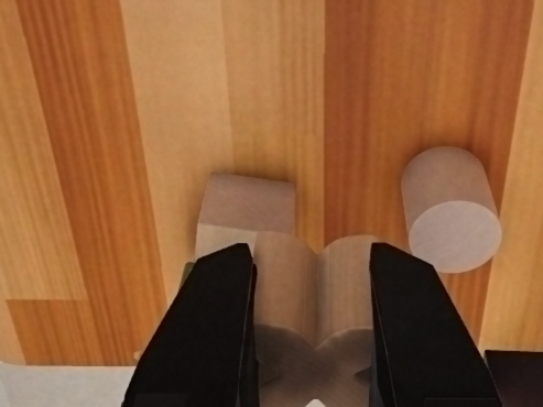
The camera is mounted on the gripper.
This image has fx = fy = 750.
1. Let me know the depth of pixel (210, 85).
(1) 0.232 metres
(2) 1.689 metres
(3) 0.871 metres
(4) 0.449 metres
(1) 0.232 metres
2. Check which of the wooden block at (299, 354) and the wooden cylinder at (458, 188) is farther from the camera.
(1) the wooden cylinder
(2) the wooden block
(1) the wooden cylinder
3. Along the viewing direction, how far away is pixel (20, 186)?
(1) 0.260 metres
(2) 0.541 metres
(1) 0.260 metres
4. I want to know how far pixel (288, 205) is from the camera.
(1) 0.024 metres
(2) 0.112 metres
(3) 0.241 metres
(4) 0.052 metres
(3) 0.241 metres
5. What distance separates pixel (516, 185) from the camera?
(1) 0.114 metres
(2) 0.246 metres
(2) 0.246 metres
